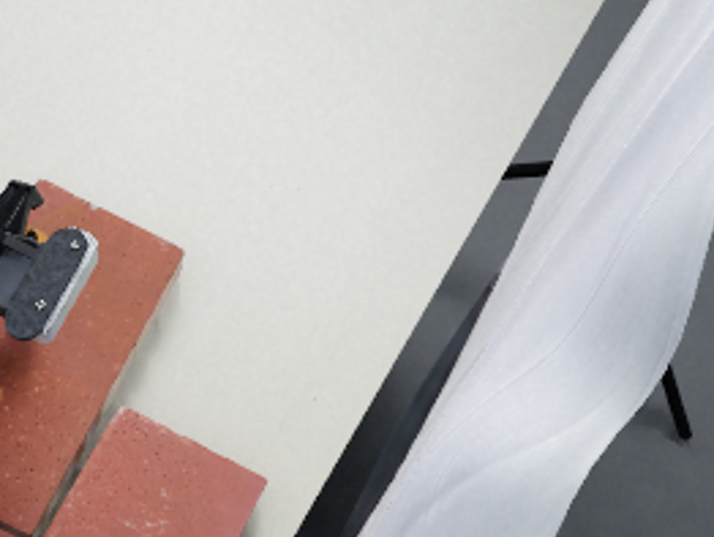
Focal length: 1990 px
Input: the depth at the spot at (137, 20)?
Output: It's about 157 cm away.
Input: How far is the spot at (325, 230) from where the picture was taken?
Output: 153 cm, roughly.
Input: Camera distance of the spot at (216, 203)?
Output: Approximately 152 cm.
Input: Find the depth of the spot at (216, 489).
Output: It's roughly 139 cm from the lens.
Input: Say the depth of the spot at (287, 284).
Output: 151 cm, roughly.
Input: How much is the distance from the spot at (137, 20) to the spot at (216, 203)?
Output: About 16 cm.
